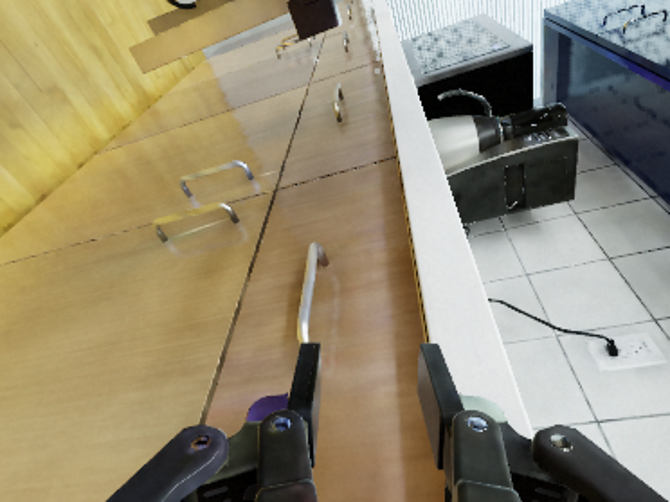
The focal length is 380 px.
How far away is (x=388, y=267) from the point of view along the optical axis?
31.7 cm

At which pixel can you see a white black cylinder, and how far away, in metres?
(479,130), 0.949 metres

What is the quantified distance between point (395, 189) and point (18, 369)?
1.362ft

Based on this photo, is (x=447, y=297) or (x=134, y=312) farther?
(x=134, y=312)

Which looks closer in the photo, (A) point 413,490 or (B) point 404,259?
(A) point 413,490

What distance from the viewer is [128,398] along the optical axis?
30.4 centimetres

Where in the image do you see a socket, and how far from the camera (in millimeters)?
(633, 358), 742 millimeters

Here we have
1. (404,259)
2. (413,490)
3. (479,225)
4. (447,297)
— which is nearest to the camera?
(413,490)

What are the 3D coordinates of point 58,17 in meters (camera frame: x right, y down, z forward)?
(-0.735, -0.628, 1.077)

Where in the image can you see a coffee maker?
(550,148)

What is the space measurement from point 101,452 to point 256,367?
0.395 feet

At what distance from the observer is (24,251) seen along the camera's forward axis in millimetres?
628

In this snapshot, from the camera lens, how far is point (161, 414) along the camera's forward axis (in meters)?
0.281

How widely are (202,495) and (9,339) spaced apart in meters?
0.476

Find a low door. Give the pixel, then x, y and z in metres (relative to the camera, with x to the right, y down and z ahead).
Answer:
(188, 103), at (-0.395, -0.405, 1.082)

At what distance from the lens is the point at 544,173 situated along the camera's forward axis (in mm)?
939

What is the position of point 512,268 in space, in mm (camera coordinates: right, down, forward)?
(498, 52, 1028)

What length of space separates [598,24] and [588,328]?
963mm

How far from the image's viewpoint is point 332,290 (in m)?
0.319

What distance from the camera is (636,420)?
0.669m

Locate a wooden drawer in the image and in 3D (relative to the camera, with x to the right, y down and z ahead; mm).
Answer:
(348, 103), at (29, -251, 656)

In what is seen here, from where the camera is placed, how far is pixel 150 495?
0.079 meters
